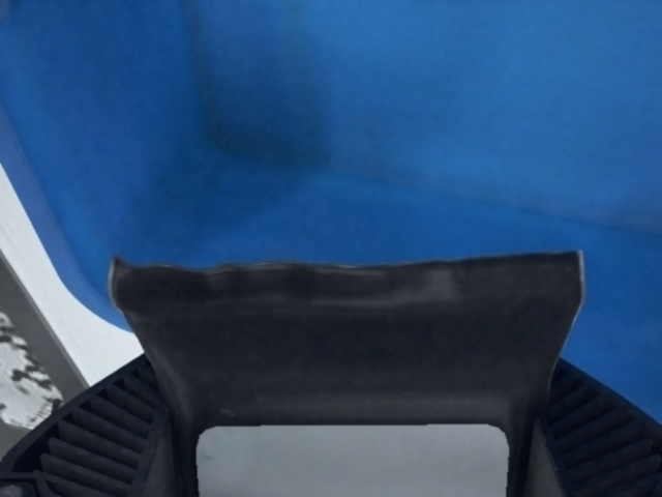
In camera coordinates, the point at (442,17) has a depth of 235 mm.
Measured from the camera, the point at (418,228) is 279 mm away.
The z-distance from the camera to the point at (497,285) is 138 mm.
